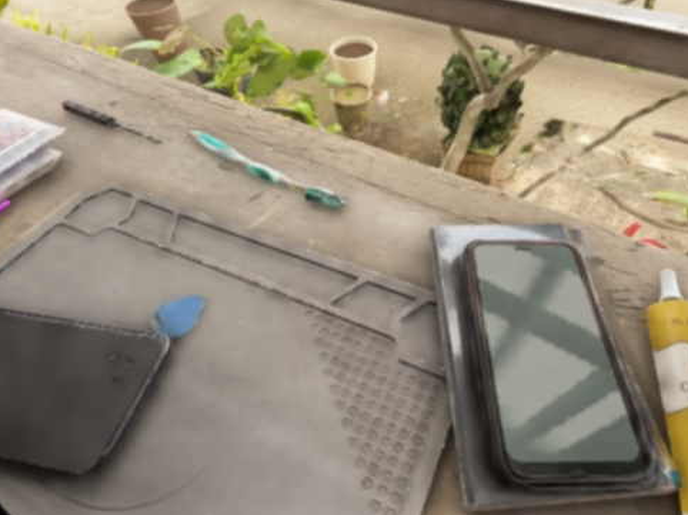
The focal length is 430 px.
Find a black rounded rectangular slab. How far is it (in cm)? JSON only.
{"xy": [47, 420], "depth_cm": 23.7}
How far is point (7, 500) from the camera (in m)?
0.22
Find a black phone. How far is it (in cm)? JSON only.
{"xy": [521, 328], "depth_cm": 24.9}
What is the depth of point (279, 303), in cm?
29.4
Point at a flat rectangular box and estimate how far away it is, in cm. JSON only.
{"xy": [456, 340], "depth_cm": 25.5}
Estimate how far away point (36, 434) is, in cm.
23.3
